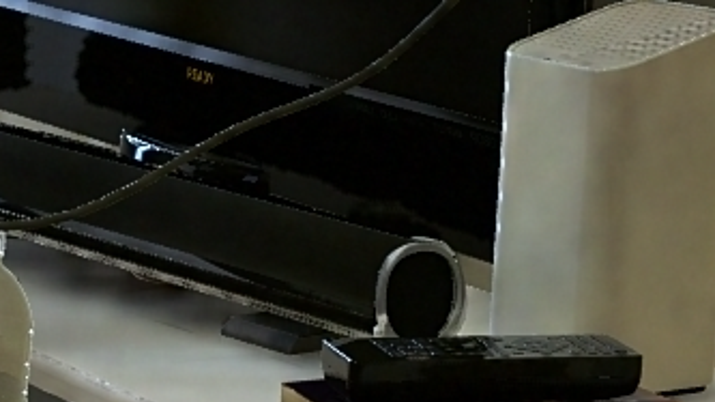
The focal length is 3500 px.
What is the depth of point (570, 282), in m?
1.932
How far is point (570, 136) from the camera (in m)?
1.919
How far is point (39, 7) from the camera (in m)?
2.516
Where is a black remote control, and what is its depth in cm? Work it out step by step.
Position in the image: (368, 362)
Edge pixels: (324, 372), (641, 367)
Span in pixels = √((641 − 324)² + (372 − 367)²) = 317 px
Actual span ≈ 16.6 cm
Distance from the camera = focal length × actual span / span in pixels = 3500 × 16.6 / 317 = 183.3 cm
